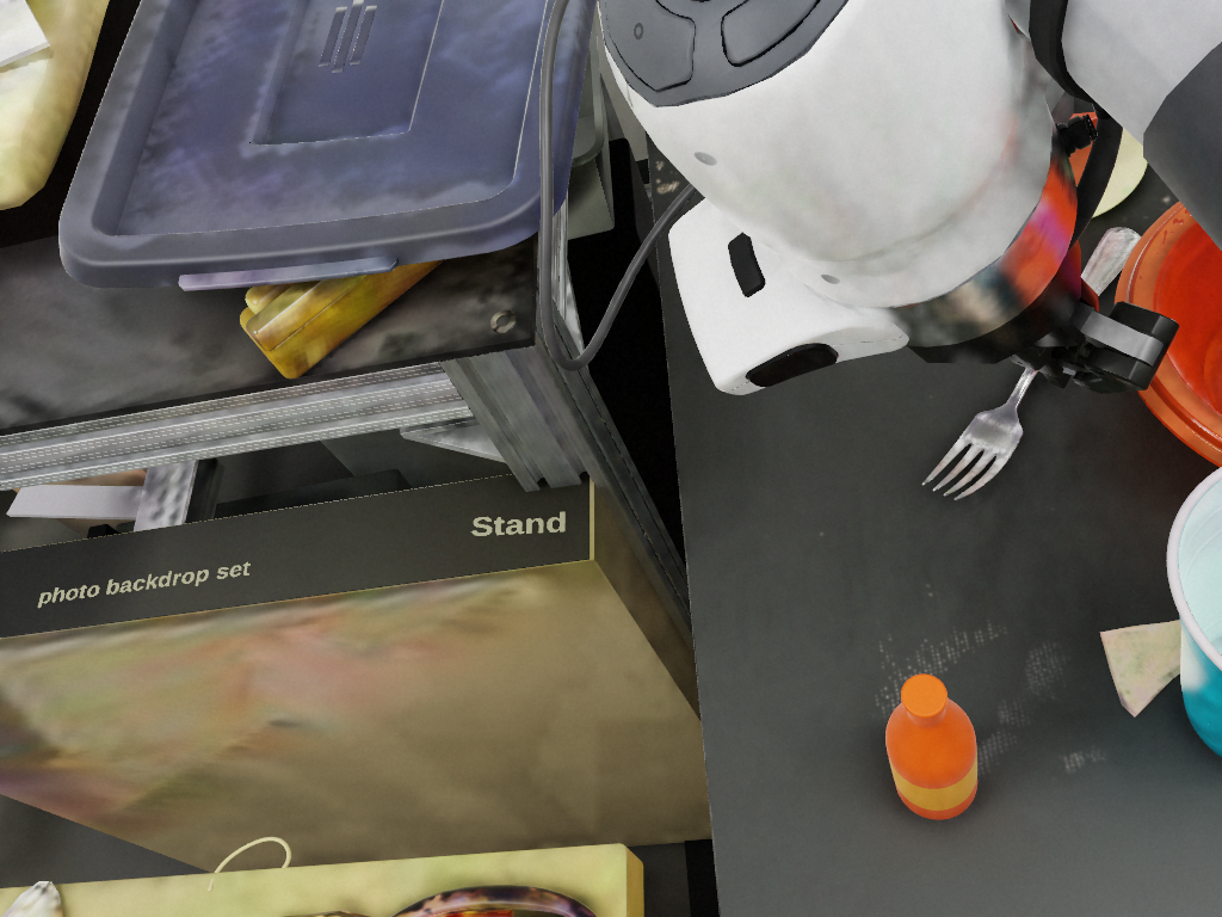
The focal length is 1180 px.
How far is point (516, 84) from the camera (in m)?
0.604
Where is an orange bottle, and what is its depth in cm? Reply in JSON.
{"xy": [936, 762], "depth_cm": 42.1}
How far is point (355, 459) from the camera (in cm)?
139.6
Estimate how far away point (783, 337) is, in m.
0.375
